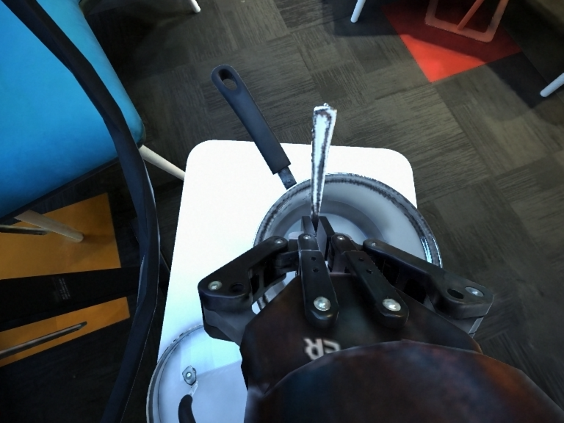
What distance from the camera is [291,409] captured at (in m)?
0.036

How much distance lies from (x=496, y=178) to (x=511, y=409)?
55.19 inches

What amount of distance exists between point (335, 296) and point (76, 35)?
1.055 metres

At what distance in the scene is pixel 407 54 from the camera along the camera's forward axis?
1.121 metres

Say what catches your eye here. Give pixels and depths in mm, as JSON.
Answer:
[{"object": "fork", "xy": [327, 117], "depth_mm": 137}]

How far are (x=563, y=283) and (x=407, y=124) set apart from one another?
3.239 ft

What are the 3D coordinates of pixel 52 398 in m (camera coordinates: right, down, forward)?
(-0.922, 0.751, 0.775)

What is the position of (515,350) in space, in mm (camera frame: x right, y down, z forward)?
(968, 576, 799)

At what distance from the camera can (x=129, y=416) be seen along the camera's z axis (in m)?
0.760

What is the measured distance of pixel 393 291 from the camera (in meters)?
0.076

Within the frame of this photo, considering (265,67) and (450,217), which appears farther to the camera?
(265,67)

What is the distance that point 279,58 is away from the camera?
1.122 meters

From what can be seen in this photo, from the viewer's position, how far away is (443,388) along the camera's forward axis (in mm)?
30

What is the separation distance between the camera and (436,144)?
0.999 meters

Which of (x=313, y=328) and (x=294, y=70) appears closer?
(x=313, y=328)

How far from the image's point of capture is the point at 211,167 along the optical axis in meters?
0.308

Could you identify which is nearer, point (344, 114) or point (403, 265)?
point (403, 265)

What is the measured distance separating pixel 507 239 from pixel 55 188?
1752 mm
